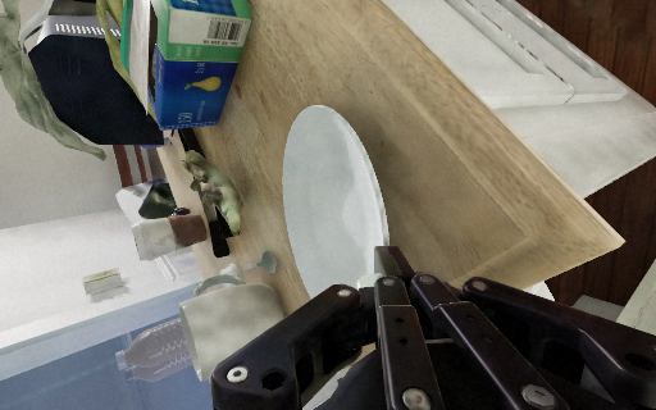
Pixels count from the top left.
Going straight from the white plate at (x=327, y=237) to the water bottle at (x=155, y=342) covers 17.3 inches.
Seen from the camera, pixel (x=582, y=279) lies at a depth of 35.2 inches.
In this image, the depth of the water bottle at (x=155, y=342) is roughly 20.5 inches.
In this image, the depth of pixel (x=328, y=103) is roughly 9.4 inches.
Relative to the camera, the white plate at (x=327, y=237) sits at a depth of 10.3 inches.
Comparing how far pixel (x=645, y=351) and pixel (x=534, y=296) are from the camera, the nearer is pixel (x=645, y=351).
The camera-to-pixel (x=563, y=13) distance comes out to 31.8 inches.
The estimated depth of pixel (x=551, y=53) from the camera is 17.3 inches.
